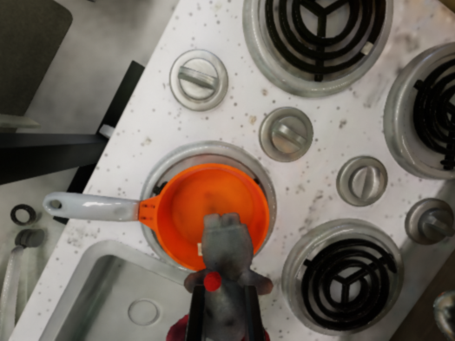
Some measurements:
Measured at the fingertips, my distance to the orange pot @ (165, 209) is 8 centimetres.
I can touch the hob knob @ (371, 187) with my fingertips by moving 14 centimetres to the right, 2 centimetres up and 10 centimetres forward.
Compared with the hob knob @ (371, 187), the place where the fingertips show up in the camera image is lower.
